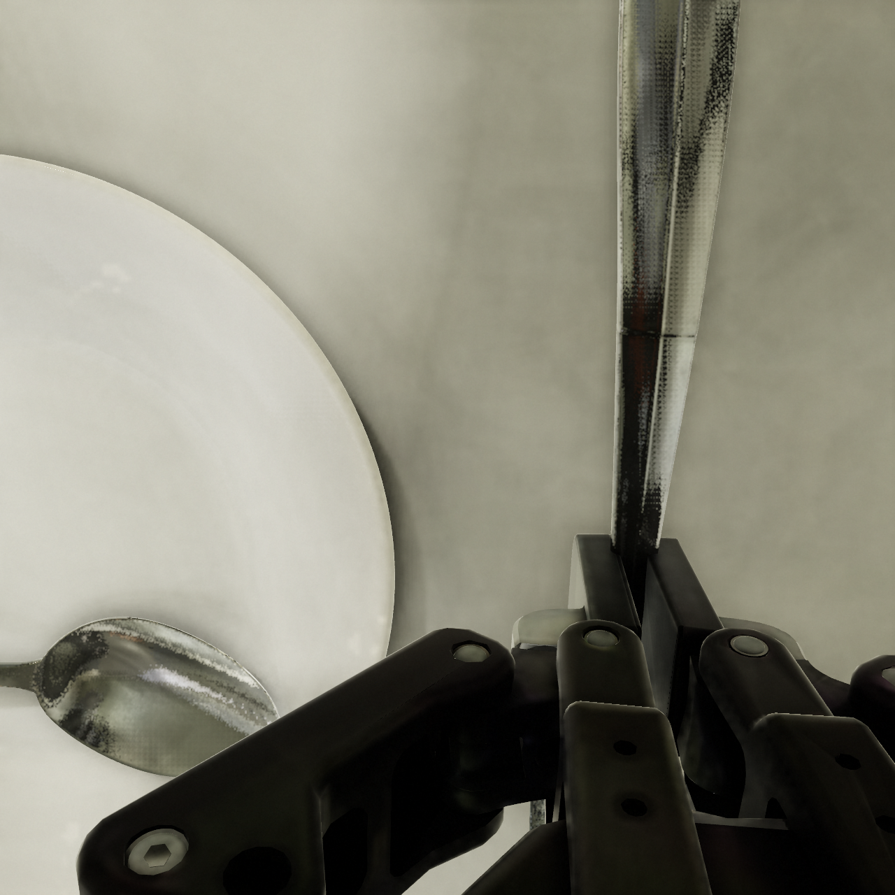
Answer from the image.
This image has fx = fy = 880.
### What's the hand-relative offset to the silver spoon at [103, 669], in cm? Return JSON. Use signs: + is right and up and forward.
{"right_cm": -11.5, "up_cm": -3.6, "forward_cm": 2.4}

